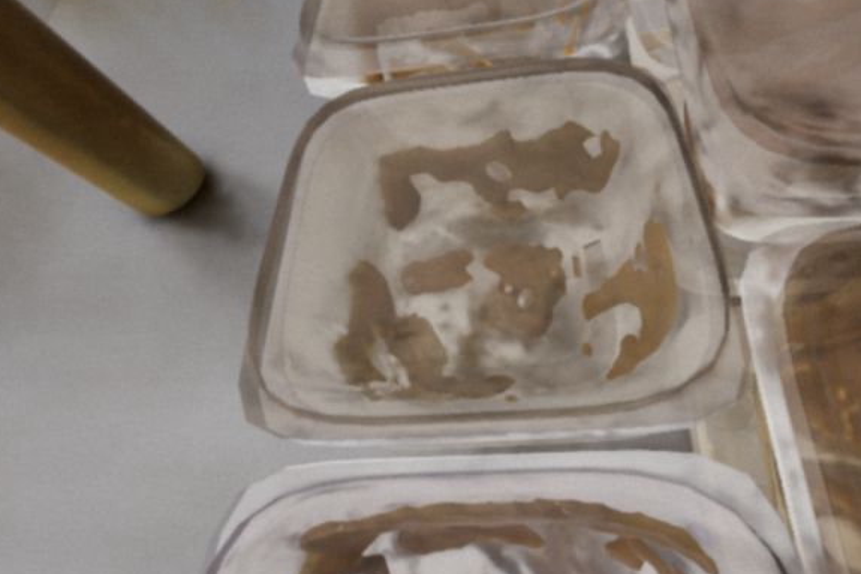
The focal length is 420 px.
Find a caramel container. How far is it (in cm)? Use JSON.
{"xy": [402, 248], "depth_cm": 11.4}
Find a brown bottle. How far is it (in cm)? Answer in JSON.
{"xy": [89, 117], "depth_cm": 22.9}
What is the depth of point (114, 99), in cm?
24.0
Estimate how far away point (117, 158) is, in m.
0.25
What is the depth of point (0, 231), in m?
0.31
